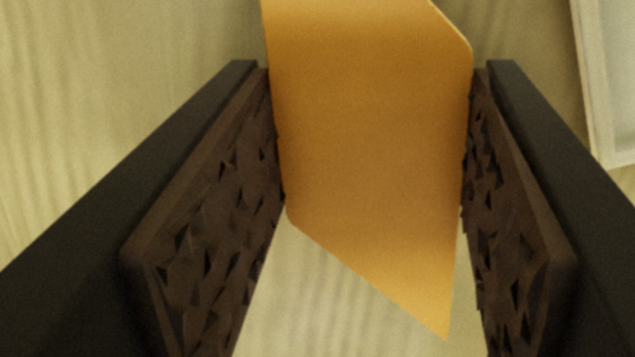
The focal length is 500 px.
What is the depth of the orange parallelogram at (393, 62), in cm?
7.1
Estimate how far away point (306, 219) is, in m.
0.087
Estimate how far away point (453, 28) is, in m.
0.069
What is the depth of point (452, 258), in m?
0.090
